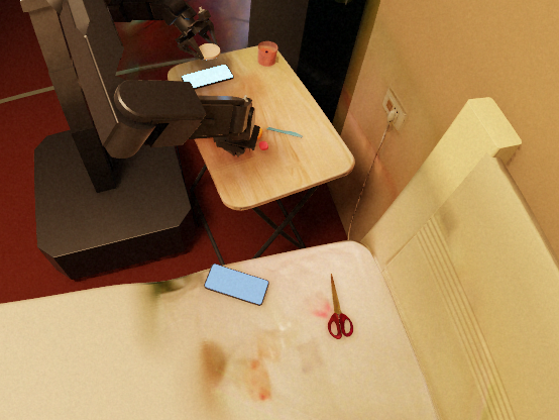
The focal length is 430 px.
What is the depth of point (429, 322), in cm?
97.8
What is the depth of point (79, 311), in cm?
102.8
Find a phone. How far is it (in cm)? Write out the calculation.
Position in the image: (234, 282)
Edges: (207, 275), (265, 293)
Apparent size = √((265 - 207)² + (293 - 275)²) = 61 px
True size ≈ 15.7 cm
Depth = focal length · true size / apparent size = 430 · 15.7 / 61 = 110.7 cm
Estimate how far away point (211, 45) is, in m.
1.272
